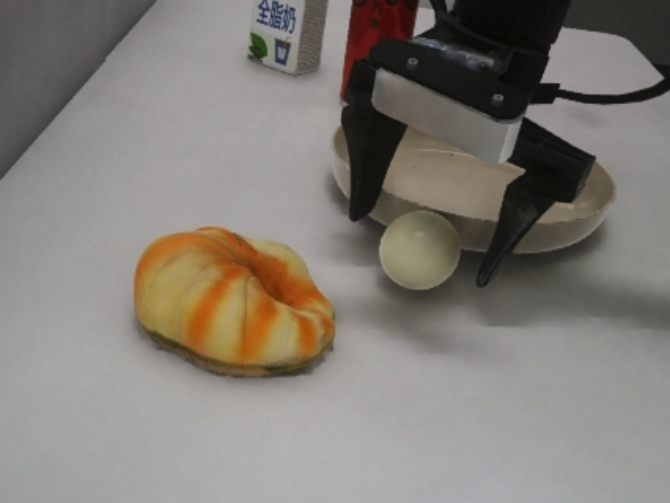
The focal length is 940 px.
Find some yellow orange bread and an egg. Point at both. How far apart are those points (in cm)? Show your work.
Yellow orange bread: at (195, 315), depth ≈ 46.0 cm
Egg: at (404, 252), depth ≈ 53.8 cm
Difference in the image plane ≈ 11.4 cm
Depth difference = 53.8 − 46.0 = 7.8 cm
Straight-line distance = √(difference in the image plane² + depth difference²) = √(11.4² + 7.8²) = 13.8 cm
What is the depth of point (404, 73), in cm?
43.5
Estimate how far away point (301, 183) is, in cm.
68.7
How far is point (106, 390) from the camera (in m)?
0.445
